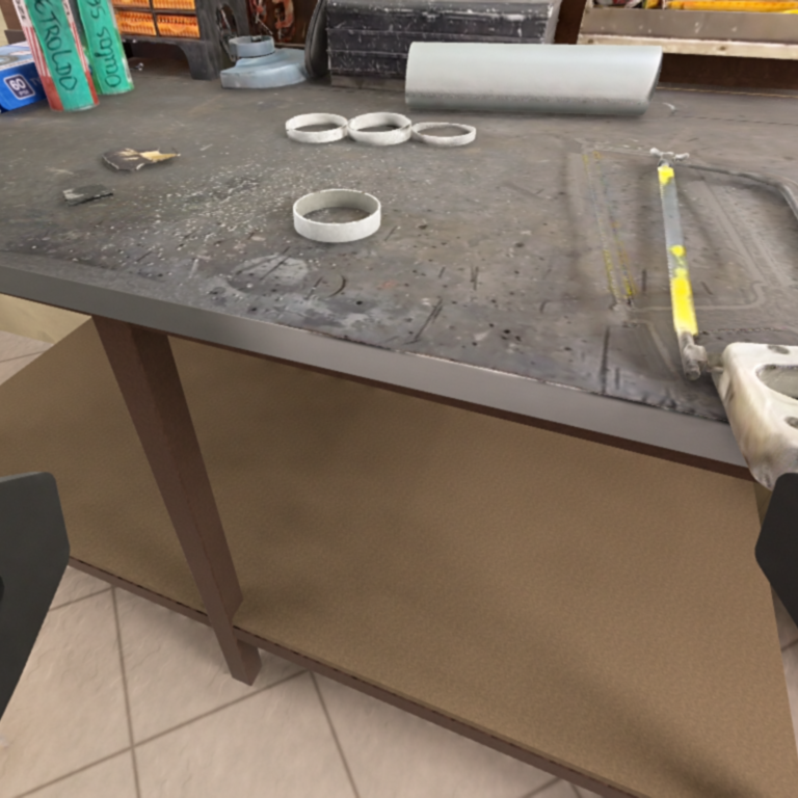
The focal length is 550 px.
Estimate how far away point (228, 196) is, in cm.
53.4
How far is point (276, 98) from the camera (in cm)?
80.9
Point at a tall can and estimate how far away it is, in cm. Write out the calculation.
Location: (59, 65)
Edges: (34, 60), (80, 44)
Size in the image = sqrt((80 - 34)^2 + (60 - 44)^2) = 49 px
Physical size: about 6.5 cm
Distance = focal length * physical size / size in the image = 550 * 6.5 / 49 = 73.0 cm
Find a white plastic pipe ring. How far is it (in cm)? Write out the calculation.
Location: (363, 227)
Edges: (294, 215), (380, 215)
Size in the image = 380 - 294 = 86 px
Physical size: about 7.2 cm
Distance = focal length * physical size / size in the image = 550 * 7.2 / 86 = 46.0 cm
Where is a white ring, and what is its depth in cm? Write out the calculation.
Location: (402, 125)
Edges: (347, 128), (411, 128)
Size in the image = 411 - 347 = 64 px
Physical size: about 7.5 cm
Distance = focal length * physical size / size in the image = 550 * 7.5 / 64 = 64.5 cm
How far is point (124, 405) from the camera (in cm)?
127.5
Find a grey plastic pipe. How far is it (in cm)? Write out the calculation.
Location: (495, 79)
Edges: (406, 75), (657, 80)
Size in the image = sqrt((657 - 406)^2 + (80 - 75)^2) = 251 px
Physical size: about 29.7 cm
Distance = focal length * physical size / size in the image = 550 * 29.7 / 251 = 65.1 cm
